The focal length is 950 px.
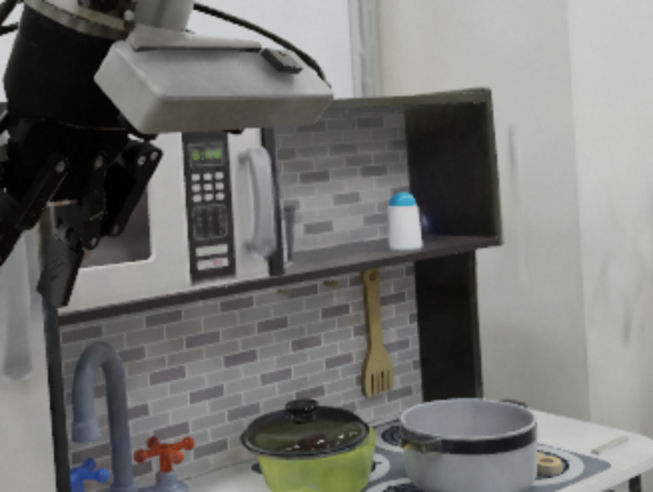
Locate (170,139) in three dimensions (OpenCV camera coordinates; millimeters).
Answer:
(-134, -92, 803)

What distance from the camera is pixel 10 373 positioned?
1.715 ft

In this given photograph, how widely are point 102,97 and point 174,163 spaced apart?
371mm

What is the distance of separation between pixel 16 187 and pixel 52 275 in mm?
88

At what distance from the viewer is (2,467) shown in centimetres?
54.8

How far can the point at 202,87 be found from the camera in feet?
1.287

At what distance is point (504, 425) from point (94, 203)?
0.595m

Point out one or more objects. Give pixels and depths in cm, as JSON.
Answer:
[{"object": "grey pot", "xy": [472, 441], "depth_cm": 87.2}, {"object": "dark transparent lid", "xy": [342, 431], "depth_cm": 89.0}, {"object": "faucet", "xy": [114, 397], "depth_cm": 83.4}, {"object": "lime green pot", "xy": [352, 471], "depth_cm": 89.0}]

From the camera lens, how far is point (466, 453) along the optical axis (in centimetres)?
87.3

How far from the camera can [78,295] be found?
75.2 cm

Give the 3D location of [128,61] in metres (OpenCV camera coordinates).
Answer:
(-0.080, -0.074, 0.373)

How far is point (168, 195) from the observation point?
804mm

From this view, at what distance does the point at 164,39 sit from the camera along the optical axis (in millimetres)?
399

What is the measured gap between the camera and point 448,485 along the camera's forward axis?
885 mm
